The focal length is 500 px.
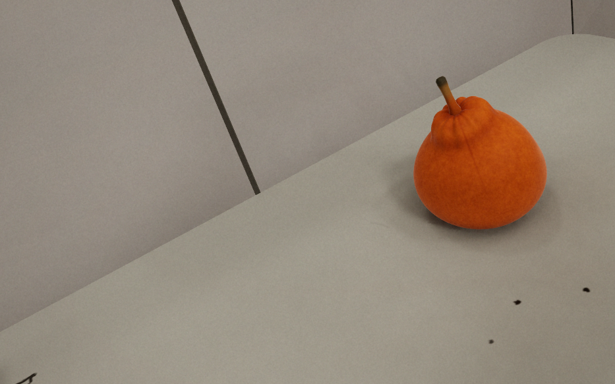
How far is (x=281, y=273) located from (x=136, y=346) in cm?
10.7

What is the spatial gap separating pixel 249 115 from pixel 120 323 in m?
0.19

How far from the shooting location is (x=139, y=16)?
14.04 inches

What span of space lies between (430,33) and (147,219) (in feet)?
1.01

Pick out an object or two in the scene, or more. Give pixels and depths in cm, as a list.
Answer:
- orange (464,157): 29.7 cm

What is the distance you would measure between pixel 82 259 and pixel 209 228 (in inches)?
4.13

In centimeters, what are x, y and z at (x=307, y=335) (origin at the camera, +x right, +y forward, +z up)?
(0.0, 30.1, -8.6)

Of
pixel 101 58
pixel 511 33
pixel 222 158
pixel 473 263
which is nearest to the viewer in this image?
pixel 473 263

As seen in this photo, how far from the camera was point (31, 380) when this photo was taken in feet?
1.10

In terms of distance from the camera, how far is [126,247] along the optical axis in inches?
16.39

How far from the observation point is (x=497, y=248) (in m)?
0.31

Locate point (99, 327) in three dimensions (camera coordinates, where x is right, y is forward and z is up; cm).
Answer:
(-14.9, 35.7, -9.7)

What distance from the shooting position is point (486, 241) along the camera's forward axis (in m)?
0.32

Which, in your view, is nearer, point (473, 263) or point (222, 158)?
point (473, 263)

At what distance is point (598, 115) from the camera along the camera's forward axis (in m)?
0.40

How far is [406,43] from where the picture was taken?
467 millimetres

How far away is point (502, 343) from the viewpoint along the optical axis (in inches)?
10.32

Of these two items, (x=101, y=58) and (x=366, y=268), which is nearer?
(x=366, y=268)
